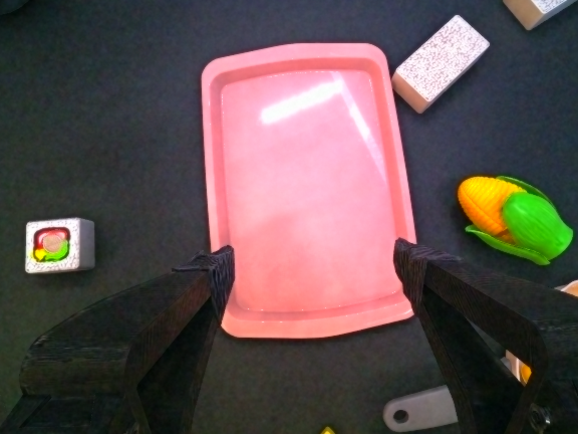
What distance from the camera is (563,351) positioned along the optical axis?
0.216 feet

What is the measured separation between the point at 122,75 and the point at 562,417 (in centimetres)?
34.2

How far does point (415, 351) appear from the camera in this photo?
26.0 centimetres

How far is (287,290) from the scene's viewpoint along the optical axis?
26.9cm

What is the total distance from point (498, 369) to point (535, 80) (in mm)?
282

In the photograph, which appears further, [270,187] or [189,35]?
[189,35]

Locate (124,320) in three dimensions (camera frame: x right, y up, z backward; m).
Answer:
(-0.035, -0.022, -0.079)

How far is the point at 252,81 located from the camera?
0.971ft

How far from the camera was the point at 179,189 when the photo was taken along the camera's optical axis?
287 millimetres

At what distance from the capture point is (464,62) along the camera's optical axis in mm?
270

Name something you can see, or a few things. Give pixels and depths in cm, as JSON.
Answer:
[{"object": "white sushi slice", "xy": [64, 247], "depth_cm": 26.2}, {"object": "toy corn cob", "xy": [527, 222], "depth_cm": 22.7}]

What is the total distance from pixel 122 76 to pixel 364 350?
29.2cm

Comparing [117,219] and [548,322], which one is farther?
[117,219]

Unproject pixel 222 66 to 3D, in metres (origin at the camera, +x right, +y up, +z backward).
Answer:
(-0.053, 0.120, -0.290)

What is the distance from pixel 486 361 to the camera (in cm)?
10.4

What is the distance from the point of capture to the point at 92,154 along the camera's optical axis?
295 mm

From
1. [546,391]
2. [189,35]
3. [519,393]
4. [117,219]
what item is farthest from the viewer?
[189,35]

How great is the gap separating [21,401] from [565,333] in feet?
0.339
